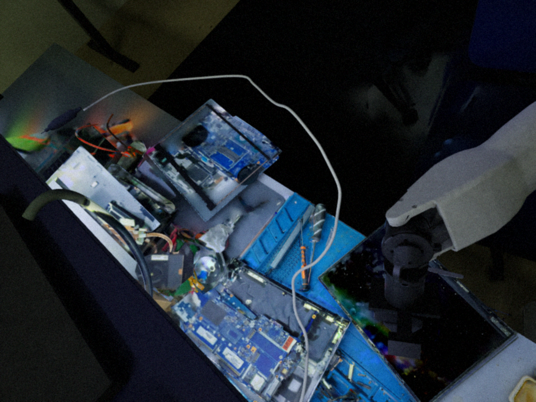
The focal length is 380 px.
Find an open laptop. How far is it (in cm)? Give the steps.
Location: (188, 146)
Endpoints: (187, 175), (235, 131)
Size in pixels = sqrt((235 - 187)^2 + (175 - 131)^2) = 65 px
True size ≈ 18.5 cm
Distance = focal length * true size / size in pixels = 380 * 18.5 / 65 = 108.2 cm
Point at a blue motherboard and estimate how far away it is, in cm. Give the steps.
Location: (259, 345)
Endpoints: (213, 353), (250, 308)
Size in pixels = sqrt((250 - 213)^2 + (353 - 308)^2) = 58 px
True size ≈ 12.1 cm
Distance = focal length * true size / size in pixels = 380 * 12.1 / 58 = 79.3 cm
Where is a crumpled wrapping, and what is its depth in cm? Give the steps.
Location: (215, 236)
Endpoints: (206, 249), (218, 224)
Size in pixels = sqrt((218 - 206)^2 + (249 - 224)^2) = 28 px
True size ≈ 6.9 cm
Distance = focal length * true size / size in pixels = 380 * 6.9 / 28 = 93.6 cm
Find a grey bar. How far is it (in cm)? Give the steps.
Location: (292, 235)
Endpoints: (268, 274), (300, 224)
Size in pixels = sqrt((300 - 268)^2 + (274 - 224)^2) = 59 px
True size ≈ 13.8 cm
Distance = focal length * true size / size in pixels = 380 * 13.8 / 59 = 88.9 cm
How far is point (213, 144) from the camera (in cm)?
108.7
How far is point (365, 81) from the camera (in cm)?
199.8
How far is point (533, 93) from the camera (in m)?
1.257
